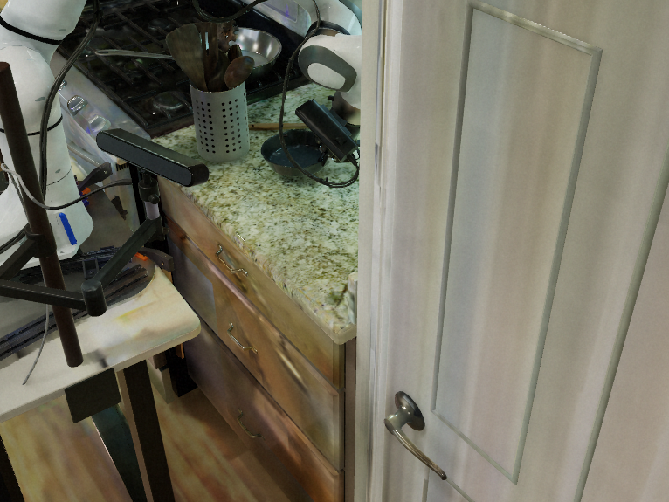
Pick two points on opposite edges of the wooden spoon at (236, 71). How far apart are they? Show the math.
Actual span ≈ 7.7 cm
Edge pixels: (225, 83), (251, 57)
Apparent span = √((251 − 225)² + (83 − 57)²) = 37 px
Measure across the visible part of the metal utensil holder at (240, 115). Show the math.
Actual span ≈ 11.8 cm
Edge pixels: (194, 122), (248, 117)
Apparent span = √((248 − 194)² + (122 − 117)²) = 54 px
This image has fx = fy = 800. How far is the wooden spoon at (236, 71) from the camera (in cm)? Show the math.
Depth = focal length × actual span ÷ apparent span = 800 × 7.7 ÷ 37 = 166.5 cm
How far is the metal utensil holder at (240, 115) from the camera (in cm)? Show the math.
Depth = focal length × actual span ÷ apparent span = 800 × 11.8 ÷ 54 = 174.8 cm
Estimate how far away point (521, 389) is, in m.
1.003
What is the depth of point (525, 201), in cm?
87.5
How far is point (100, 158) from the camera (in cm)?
190.1
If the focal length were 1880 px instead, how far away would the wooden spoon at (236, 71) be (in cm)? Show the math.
Depth = focal length × actual span ÷ apparent span = 1880 × 7.7 ÷ 37 = 391.2 cm
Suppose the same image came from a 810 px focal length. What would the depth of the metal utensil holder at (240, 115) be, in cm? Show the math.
Depth = focal length × actual span ÷ apparent span = 810 × 11.8 ÷ 54 = 177.0 cm
